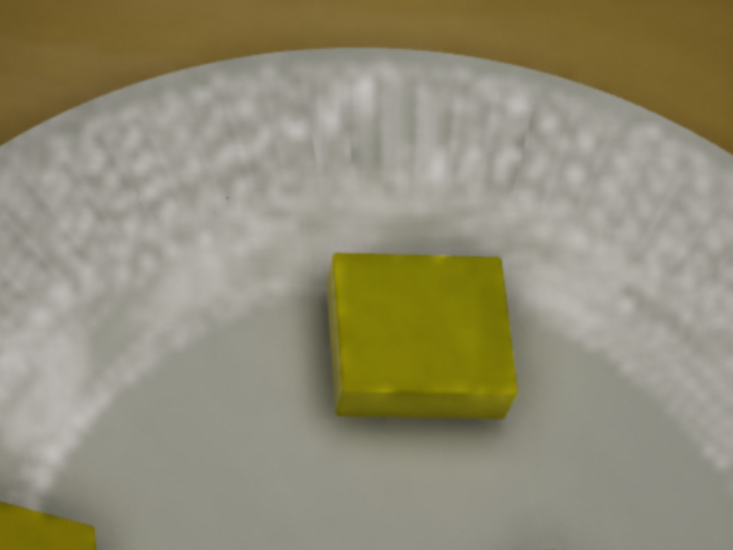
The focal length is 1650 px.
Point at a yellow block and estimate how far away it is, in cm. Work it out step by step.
Pixel: (400, 316)
Edge pixels: (330, 334), (510, 337)
Size in the image = √((510 - 330)² + (337 - 334)²) = 180 px
Actual size ≈ 3.2 cm
Distance = focal length · actual size / size in the image = 1650 · 3.2 / 180 = 29.3 cm
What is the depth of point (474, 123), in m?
0.315
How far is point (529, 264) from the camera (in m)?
0.312
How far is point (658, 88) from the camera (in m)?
0.342
